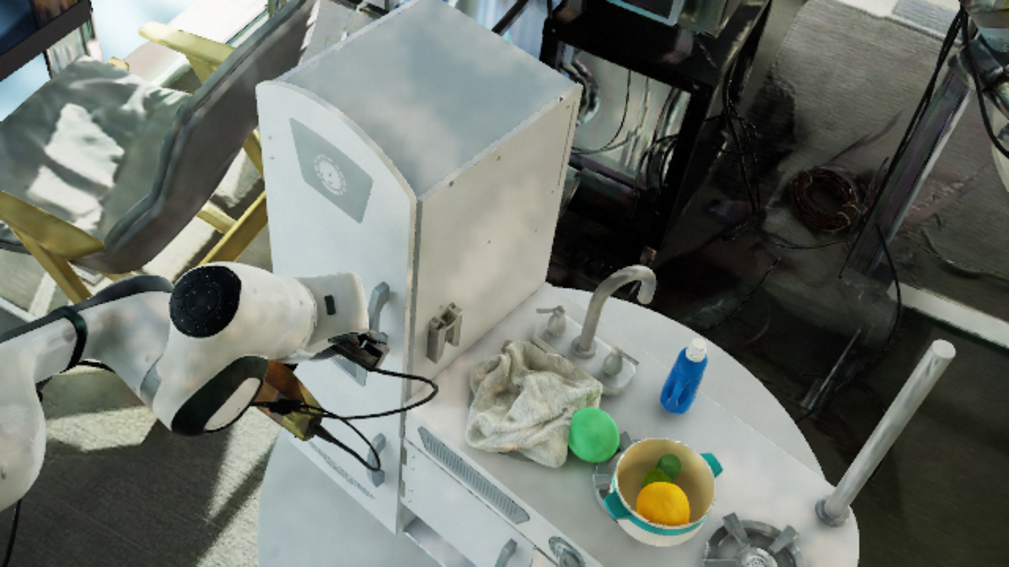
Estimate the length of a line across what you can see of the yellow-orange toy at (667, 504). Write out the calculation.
Real span ≈ 6.2 cm
Opposite edges: (636, 504), (688, 504)
Apparent span = 688 − 636 = 52 px
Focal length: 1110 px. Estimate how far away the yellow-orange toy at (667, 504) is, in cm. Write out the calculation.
Distance = focal length × real span ÷ apparent span = 1110 × 6.2 ÷ 52 = 132.3 cm
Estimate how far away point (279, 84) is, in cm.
123.9
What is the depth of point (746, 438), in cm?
149.2
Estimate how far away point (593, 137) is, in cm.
311.4
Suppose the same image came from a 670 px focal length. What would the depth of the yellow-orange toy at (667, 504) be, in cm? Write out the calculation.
Distance = focal length × real span ÷ apparent span = 670 × 6.2 ÷ 52 = 79.9 cm
